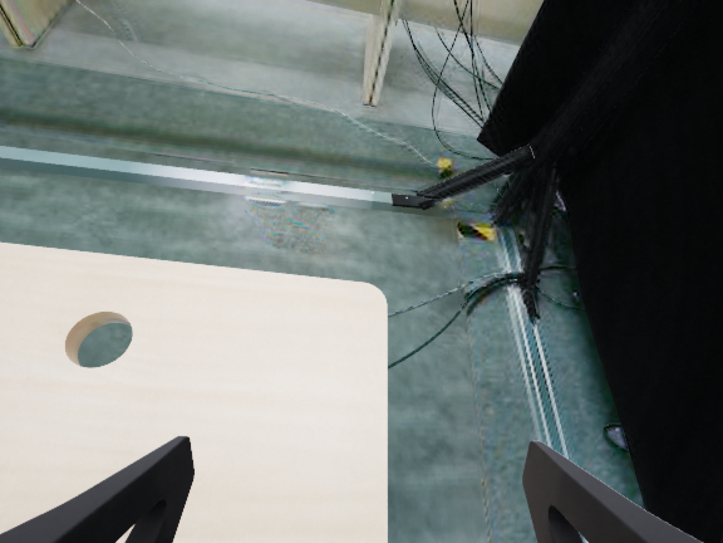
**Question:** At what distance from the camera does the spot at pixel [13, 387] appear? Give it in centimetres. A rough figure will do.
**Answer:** 32

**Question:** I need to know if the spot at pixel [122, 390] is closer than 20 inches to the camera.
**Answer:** Yes

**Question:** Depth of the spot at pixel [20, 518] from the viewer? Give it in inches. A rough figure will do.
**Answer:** 11

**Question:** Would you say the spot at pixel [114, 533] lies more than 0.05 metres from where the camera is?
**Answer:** Yes

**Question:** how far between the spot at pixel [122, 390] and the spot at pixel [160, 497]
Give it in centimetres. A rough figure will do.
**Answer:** 28

